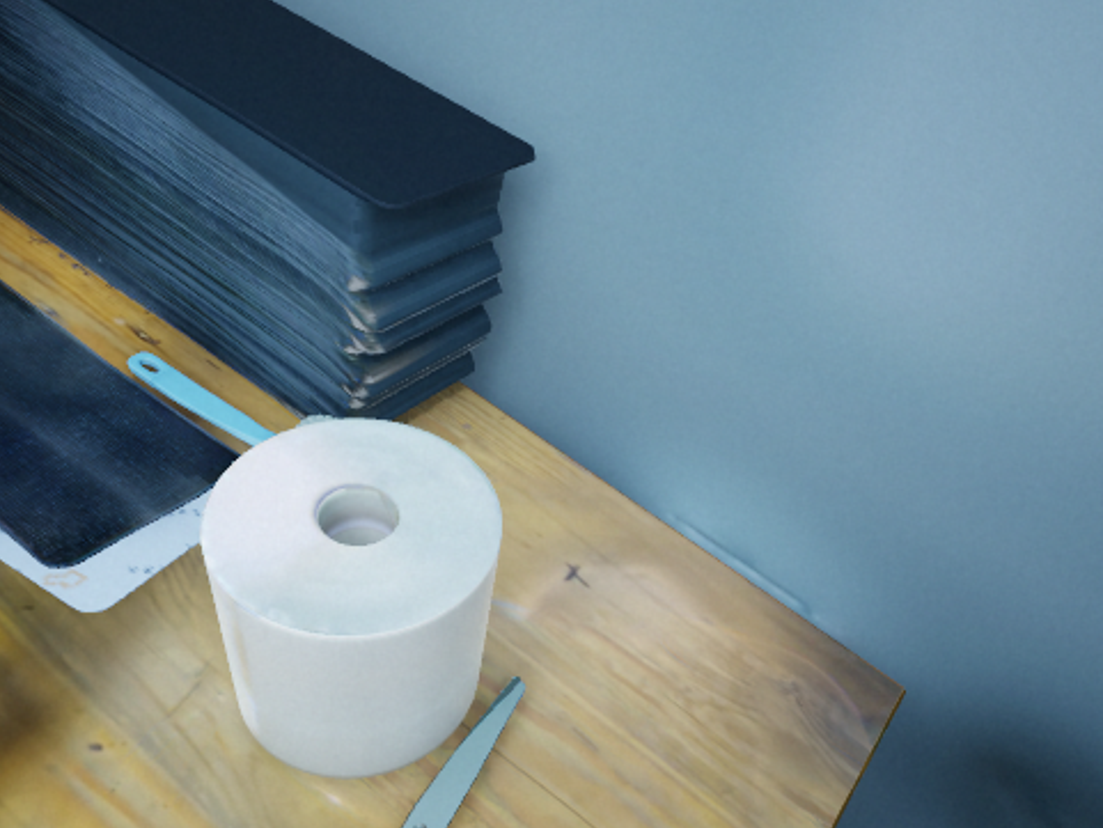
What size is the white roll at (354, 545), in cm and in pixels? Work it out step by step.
Real size ≈ 14.3 cm
Opposite edges: (325, 420), (406, 765)
Size in pixels = √((406 - 325)² + (765 - 420)²) = 354 px
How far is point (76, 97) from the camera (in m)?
0.43
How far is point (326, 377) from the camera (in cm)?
42.4
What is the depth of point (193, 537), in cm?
39.2
